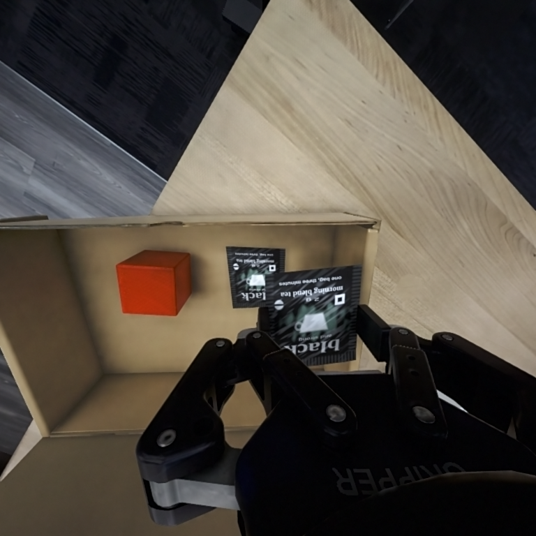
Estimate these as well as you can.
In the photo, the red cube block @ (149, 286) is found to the left of the gripper.
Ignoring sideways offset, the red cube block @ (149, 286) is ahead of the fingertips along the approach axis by 4.1 cm.
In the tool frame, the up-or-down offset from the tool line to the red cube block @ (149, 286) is 0.9 cm up.
